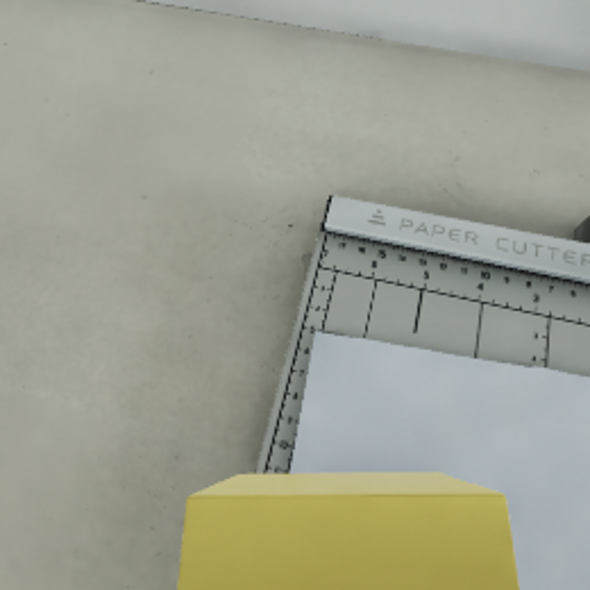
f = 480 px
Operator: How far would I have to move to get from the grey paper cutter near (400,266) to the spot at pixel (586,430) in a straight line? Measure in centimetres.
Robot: 10.2 centimetres.
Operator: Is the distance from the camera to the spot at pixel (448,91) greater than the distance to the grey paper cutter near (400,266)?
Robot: Yes.
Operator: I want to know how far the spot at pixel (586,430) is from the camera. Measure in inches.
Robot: 8.1 inches.
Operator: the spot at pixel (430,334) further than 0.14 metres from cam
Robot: Yes.
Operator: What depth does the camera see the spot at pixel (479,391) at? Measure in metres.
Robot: 0.214 metres.
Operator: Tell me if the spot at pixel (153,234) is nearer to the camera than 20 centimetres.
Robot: No.
